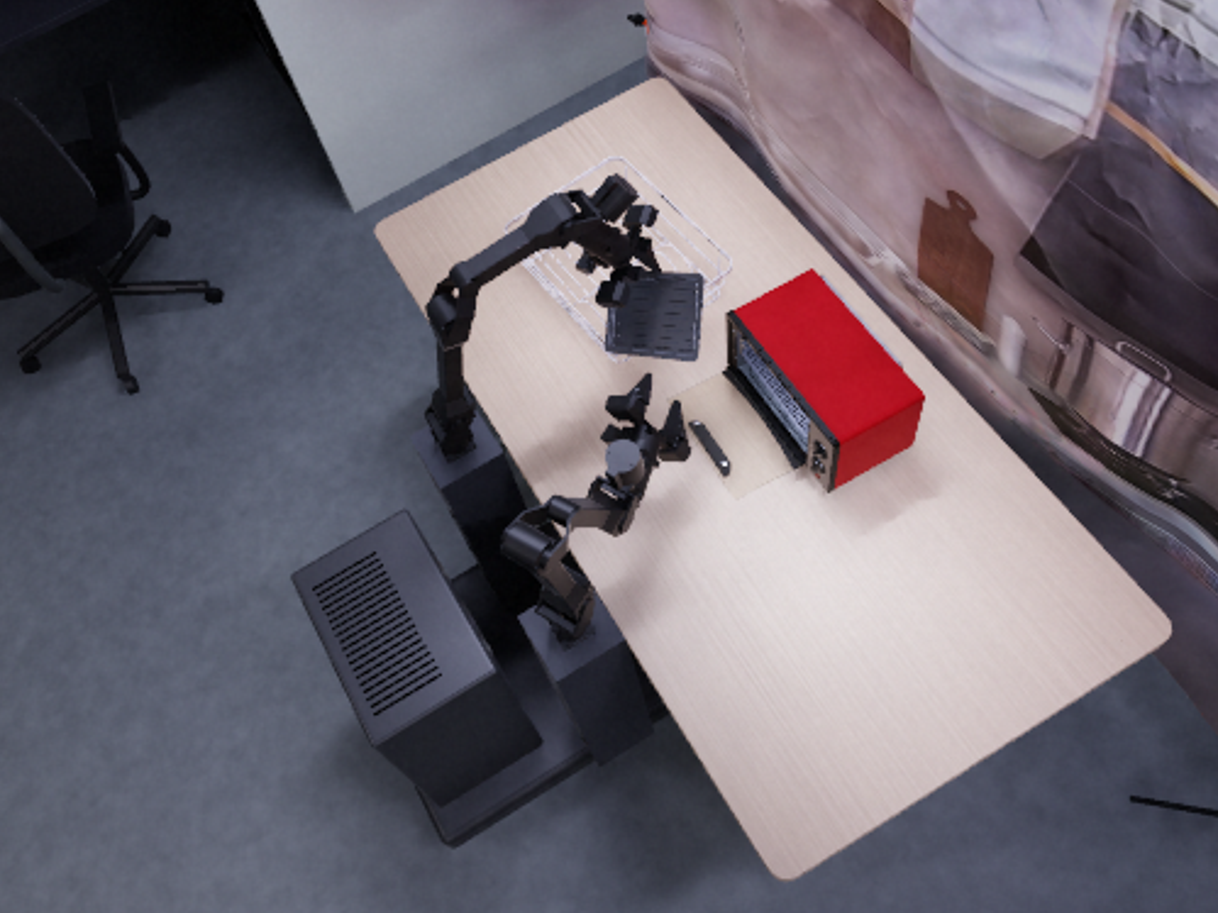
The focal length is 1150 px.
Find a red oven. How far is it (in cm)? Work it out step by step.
Position in the image: (806, 311)
Endpoints: (705, 457), (878, 338)
Apparent size = sqrt((878 - 705)^2 + (457 - 338)^2) = 210 px
True size: about 36.8 cm
Depth = focal length * true size / apparent size = 1150 * 36.8 / 210 = 201.5 cm
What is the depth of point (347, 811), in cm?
264.1
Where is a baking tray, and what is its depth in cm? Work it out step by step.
Position in the image: (660, 306)
Endpoints: (651, 355), (657, 271)
Apparent size = sqrt((657 - 651)^2 + (355 - 271)^2) = 84 px
True size: about 15.0 cm
Depth = focal length * true size / apparent size = 1150 * 15.0 / 84 = 205.4 cm
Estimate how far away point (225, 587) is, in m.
2.994
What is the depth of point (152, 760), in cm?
278.6
